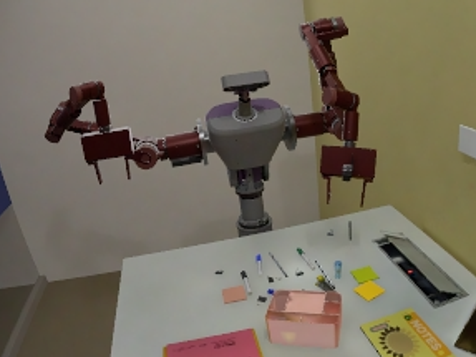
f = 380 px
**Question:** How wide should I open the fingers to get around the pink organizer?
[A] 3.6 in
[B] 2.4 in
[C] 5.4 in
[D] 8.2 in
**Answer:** [D] 8.2 in

